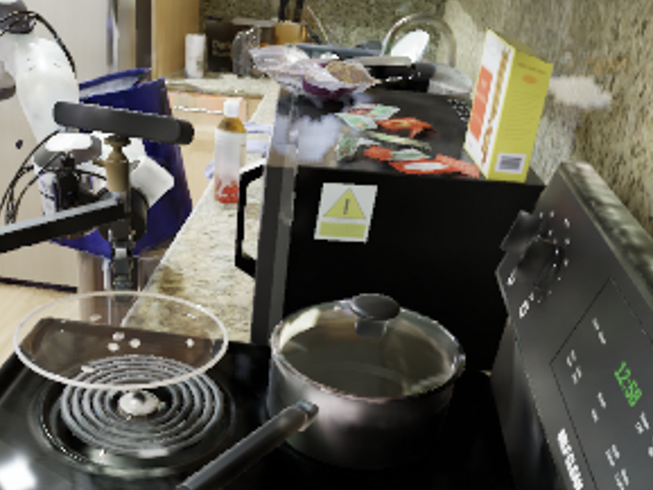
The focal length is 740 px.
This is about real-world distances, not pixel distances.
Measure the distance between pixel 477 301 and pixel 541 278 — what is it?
26.4 cm

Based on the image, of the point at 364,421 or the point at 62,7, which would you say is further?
the point at 62,7

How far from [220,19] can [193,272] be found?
173.3 cm

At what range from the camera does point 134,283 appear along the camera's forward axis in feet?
5.859

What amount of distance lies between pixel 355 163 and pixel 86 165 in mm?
477

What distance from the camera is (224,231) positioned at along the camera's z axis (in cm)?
143.5

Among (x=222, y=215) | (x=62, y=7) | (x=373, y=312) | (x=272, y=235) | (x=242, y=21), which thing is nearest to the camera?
(x=373, y=312)

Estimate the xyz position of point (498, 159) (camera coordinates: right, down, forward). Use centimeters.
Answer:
(20.4, -10.1, 91.2)

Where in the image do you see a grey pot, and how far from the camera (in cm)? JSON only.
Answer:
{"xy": [376, 436], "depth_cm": 71.1}

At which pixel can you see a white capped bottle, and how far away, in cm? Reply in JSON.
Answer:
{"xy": [236, 145], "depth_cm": 151.6}

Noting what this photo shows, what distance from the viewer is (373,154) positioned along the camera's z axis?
96.2 centimetres

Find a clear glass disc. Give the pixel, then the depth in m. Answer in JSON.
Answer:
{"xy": [159, 328], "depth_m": 0.940}

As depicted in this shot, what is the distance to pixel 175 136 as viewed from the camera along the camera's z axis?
0.818 metres

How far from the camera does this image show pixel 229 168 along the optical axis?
1.531m

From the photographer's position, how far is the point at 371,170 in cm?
91.2

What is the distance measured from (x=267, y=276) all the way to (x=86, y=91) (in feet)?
3.324

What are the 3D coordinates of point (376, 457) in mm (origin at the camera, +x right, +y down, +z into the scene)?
(50, 210, 722)

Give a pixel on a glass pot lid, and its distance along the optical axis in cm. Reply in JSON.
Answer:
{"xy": [340, 342], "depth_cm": 75.2}

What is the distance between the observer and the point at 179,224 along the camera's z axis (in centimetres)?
192.1

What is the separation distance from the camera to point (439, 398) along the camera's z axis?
730 millimetres

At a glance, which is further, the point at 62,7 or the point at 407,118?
the point at 62,7
